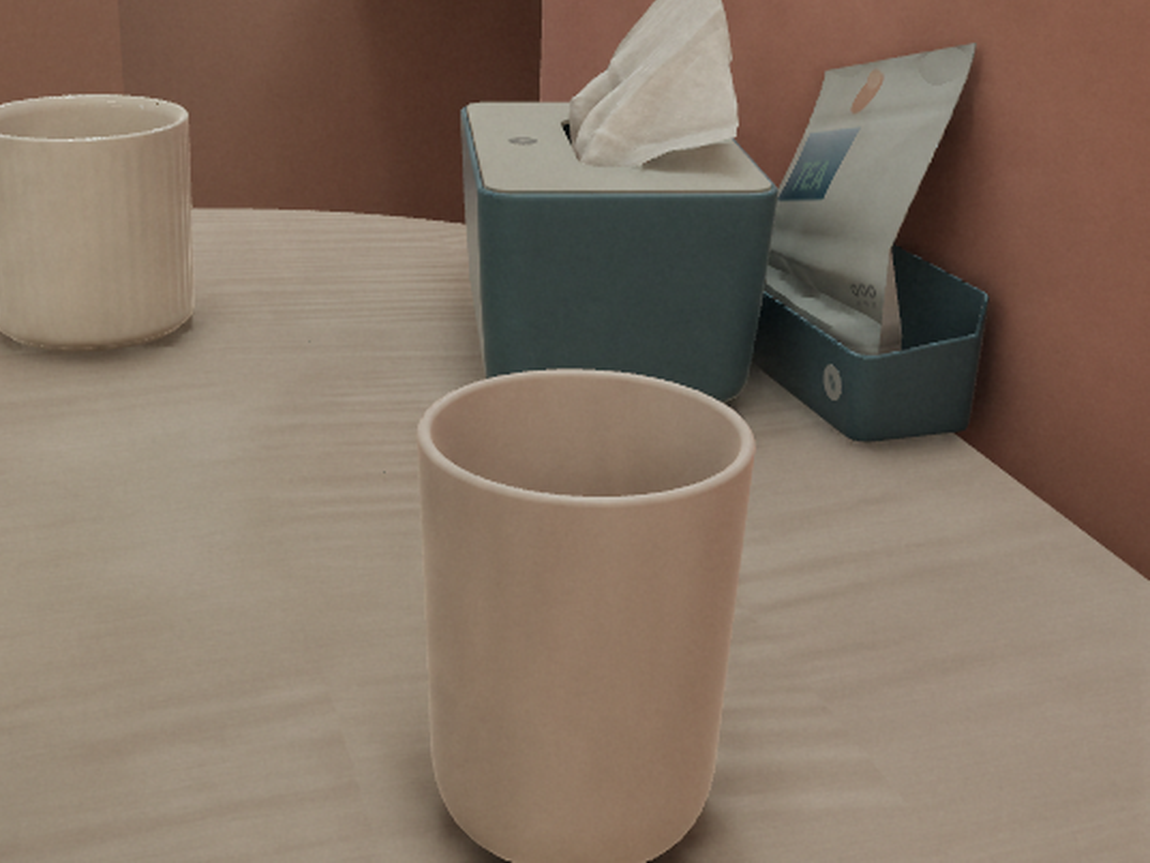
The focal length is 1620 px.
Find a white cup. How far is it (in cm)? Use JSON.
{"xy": [63, 266], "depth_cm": 67.1}
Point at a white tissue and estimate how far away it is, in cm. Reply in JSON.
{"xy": [611, 118], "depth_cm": 64.3}
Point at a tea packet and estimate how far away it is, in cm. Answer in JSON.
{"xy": [904, 106], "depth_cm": 63.0}
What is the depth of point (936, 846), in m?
0.39
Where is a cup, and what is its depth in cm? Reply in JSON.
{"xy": [598, 607], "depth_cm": 33.8}
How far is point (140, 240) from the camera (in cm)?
67.8
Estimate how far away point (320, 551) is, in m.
0.52
